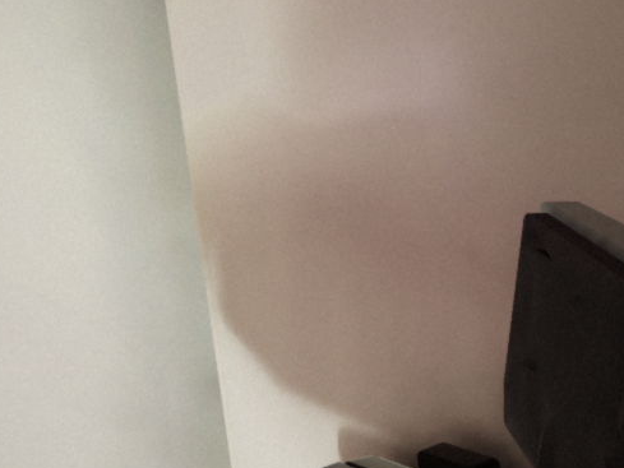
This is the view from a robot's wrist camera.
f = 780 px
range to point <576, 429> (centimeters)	6.8
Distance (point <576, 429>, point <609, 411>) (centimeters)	0.6
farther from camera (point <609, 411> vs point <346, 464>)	point <346, 464>
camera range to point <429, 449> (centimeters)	16.0
